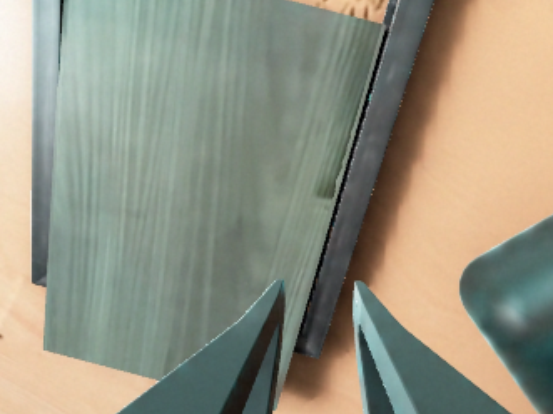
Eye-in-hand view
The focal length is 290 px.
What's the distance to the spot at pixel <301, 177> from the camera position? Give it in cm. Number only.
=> 20.8
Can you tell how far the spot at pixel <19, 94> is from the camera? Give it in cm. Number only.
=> 24.5
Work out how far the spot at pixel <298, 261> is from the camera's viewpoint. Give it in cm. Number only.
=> 22.5
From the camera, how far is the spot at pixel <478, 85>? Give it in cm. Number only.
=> 18.5
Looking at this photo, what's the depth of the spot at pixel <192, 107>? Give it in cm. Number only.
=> 20.8
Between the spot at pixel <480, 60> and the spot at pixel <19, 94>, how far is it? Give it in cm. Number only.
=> 34.4
